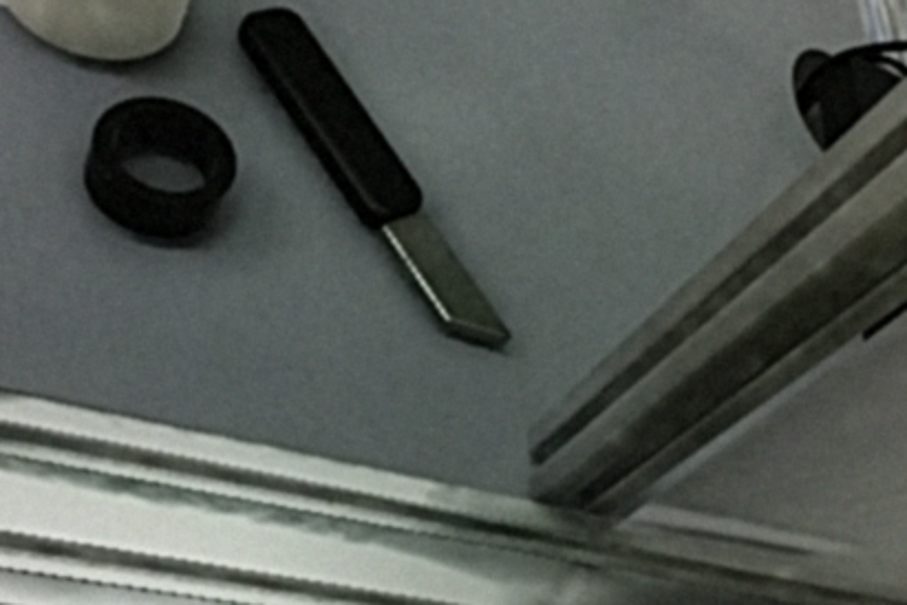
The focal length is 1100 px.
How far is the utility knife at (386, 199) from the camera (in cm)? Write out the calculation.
Physical size ≈ 15.0 cm
Opposite edges: (256, 11), (483, 339)
Size in the image = √((483 - 256)² + (339 - 11)²) = 399 px
Distance = focal length × physical size / size in the image = 1100 × 15.0 / 399 = 41.4 cm
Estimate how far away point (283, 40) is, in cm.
40.8
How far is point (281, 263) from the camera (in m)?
0.371
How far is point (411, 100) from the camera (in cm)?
44.2
